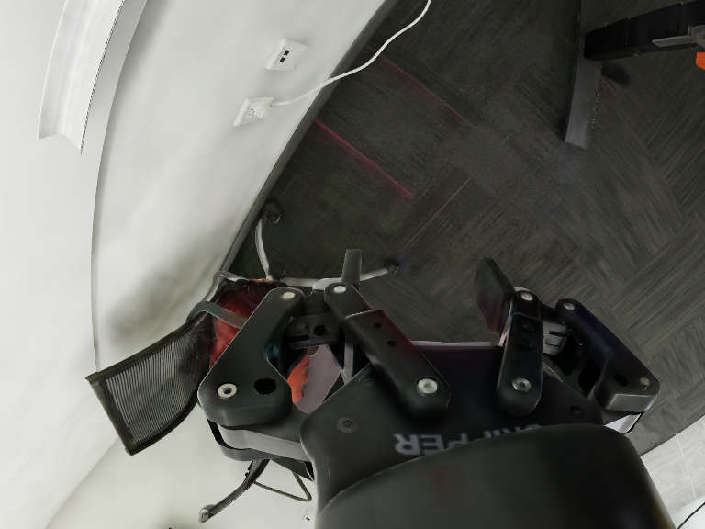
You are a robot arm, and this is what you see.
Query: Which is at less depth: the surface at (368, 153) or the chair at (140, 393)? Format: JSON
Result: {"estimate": "chair at (140, 393)"}
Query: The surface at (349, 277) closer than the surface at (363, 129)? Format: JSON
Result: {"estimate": true}
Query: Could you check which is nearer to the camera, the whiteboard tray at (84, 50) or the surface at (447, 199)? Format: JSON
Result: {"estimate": "whiteboard tray at (84, 50)"}
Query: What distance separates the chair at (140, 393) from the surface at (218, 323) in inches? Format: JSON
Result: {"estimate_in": 12.2}
